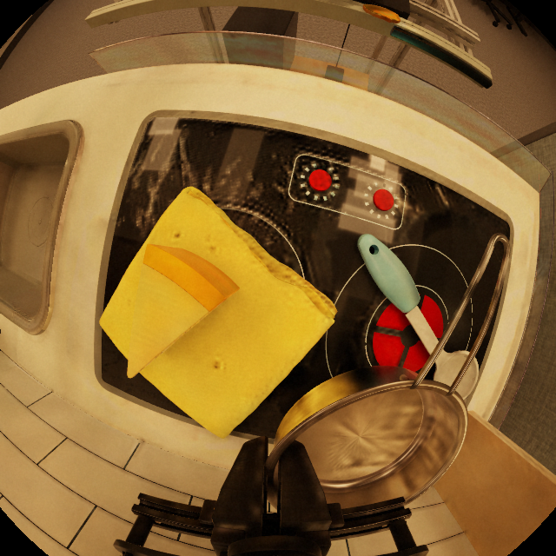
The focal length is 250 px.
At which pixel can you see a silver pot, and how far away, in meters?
(403, 446), 0.109 meters

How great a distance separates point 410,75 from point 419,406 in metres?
0.19

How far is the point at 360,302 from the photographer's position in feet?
0.42

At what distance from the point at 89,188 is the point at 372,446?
23.8 centimetres

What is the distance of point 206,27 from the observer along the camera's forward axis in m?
0.35

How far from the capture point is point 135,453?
4.93 inches

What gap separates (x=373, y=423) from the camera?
106mm

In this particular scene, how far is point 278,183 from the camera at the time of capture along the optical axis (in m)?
0.12

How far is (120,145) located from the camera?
12.7 centimetres

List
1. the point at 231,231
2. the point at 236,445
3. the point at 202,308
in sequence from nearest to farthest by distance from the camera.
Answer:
the point at 202,308 < the point at 231,231 < the point at 236,445

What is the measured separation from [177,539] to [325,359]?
0.14 m

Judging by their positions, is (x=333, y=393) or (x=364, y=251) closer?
(x=333, y=393)

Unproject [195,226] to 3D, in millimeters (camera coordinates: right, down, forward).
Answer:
(-41, -26, 118)

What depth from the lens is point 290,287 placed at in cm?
11.9

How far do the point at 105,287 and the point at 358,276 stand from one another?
15.0 centimetres

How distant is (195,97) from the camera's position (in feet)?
0.41

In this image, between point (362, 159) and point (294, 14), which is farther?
point (294, 14)

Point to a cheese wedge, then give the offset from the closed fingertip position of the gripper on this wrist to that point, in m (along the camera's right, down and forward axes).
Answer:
[160, 317], offset (-0.040, -0.069, -0.016)

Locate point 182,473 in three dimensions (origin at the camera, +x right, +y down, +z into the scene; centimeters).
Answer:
(-6.5, 13.3, 12.3)

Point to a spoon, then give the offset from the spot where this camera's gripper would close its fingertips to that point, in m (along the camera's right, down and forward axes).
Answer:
(392, 284), offset (0.063, -0.080, 0.021)
